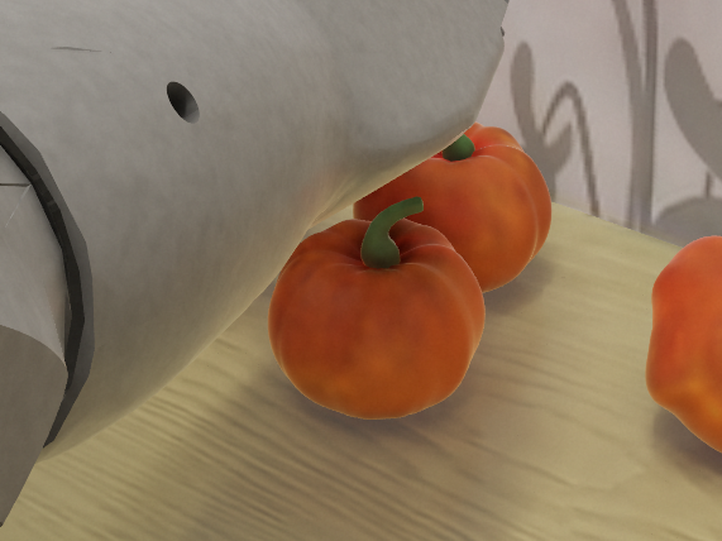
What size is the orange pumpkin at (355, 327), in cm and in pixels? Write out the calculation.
Actual span ≈ 8.1 cm
Endpoints: (278, 363), (474, 274)
Span in the image = √((474 − 278)² + (363 − 274)²) = 215 px
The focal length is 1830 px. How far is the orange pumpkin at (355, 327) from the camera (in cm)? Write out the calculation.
Depth = focal length × actual span / span in the image = 1830 × 8.1 / 215 = 68.9 cm
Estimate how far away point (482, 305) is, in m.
0.704
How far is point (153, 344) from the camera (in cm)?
38.5
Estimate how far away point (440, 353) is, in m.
0.677
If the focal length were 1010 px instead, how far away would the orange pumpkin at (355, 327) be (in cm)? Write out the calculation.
Depth = focal length × actual span / span in the image = 1010 × 8.1 / 215 = 38.1 cm
